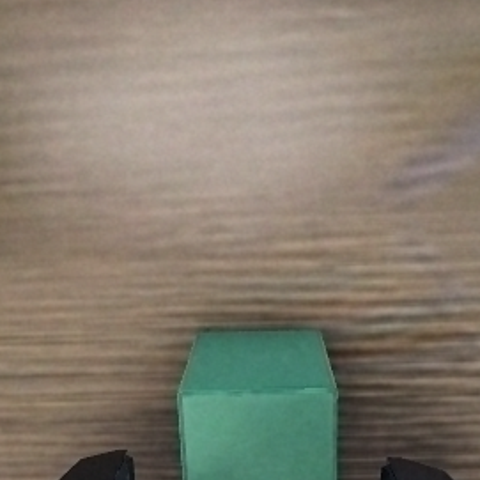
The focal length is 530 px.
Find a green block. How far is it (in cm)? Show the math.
Pixel: (254, 418)
Edge pixels: (182, 464), (336, 464)
Span in the image = 336 − 182 = 154 px
True span ≈ 2.8 cm
Depth = focal length × true span ÷ span in the image = 530 × 2.8 ÷ 154 = 9.6 cm
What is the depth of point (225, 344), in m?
0.114
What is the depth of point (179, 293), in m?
0.120
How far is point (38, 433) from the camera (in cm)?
13.0
